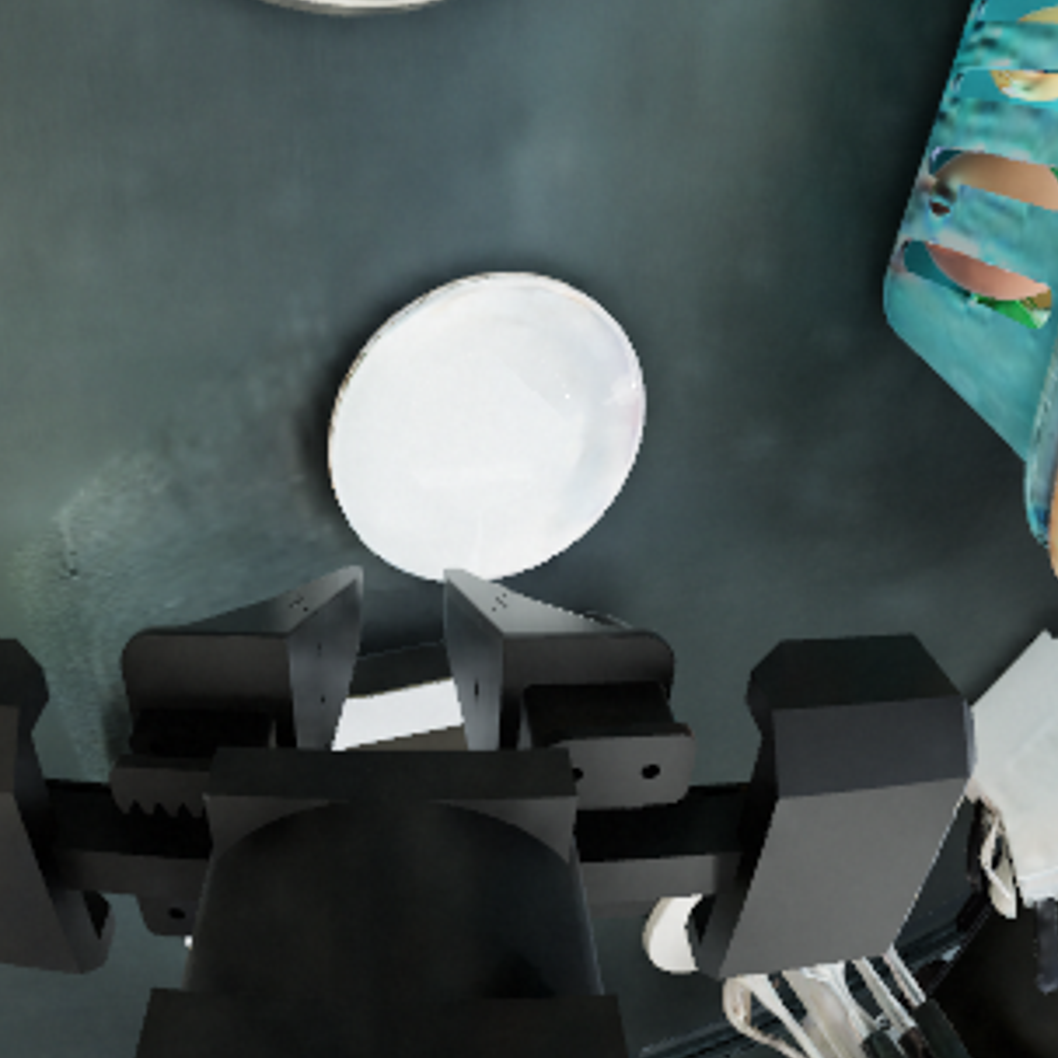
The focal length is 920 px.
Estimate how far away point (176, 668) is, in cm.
14.6
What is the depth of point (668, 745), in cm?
13.0
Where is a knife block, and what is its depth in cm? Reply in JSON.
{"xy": [1038, 759], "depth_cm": 40.8}
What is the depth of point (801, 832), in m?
0.121
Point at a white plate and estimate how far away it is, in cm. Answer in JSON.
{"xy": [549, 382], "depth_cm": 26.9}
